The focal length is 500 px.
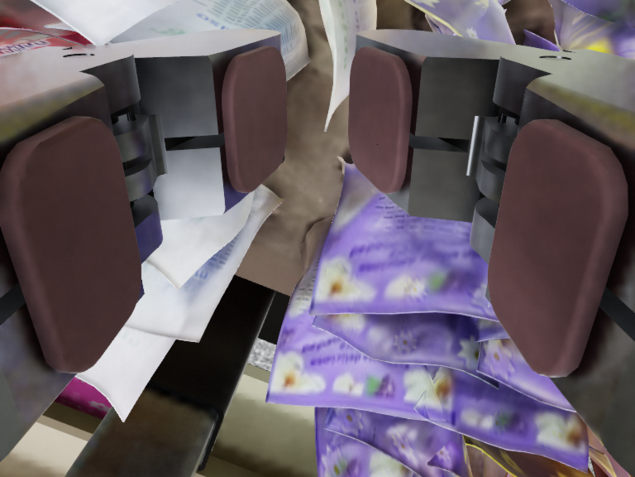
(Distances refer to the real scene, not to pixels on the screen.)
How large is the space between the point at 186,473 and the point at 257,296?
13.39 inches

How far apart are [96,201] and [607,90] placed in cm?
6.5

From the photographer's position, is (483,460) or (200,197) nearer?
(200,197)

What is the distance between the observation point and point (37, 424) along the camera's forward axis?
1289mm

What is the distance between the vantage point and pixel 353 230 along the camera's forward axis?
26.6 centimetres

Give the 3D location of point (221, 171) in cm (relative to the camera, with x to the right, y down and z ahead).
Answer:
(-2.0, -1.4, 10.5)

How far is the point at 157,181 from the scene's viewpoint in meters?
0.10

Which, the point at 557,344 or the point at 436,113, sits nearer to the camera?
the point at 557,344

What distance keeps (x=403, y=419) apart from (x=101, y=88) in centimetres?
28.3

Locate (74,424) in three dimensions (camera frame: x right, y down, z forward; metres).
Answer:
(-0.848, 0.647, 1.752)

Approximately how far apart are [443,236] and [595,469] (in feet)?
0.58

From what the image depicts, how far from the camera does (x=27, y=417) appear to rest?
2.23 inches

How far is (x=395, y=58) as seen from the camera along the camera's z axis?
10.2 centimetres

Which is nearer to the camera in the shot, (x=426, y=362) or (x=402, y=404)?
(x=426, y=362)

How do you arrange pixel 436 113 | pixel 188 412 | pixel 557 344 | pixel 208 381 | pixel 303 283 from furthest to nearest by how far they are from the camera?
pixel 208 381 → pixel 188 412 → pixel 303 283 → pixel 436 113 → pixel 557 344

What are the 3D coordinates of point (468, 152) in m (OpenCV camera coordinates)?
(0.030, -0.017, 0.100)

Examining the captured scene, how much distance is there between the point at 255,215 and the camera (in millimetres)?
378

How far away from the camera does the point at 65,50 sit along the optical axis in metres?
0.09

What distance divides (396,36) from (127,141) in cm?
6.9

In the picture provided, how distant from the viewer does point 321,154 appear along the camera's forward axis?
1.306 feet

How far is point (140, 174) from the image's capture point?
0.297 ft

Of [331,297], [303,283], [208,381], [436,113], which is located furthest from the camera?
[208,381]

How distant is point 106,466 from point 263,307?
1.173 ft
